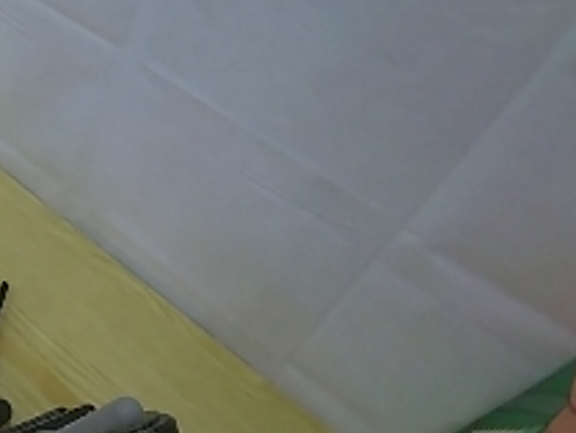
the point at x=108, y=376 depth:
60.8 cm
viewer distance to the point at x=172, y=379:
64.4 cm
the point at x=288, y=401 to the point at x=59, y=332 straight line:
28.1 cm
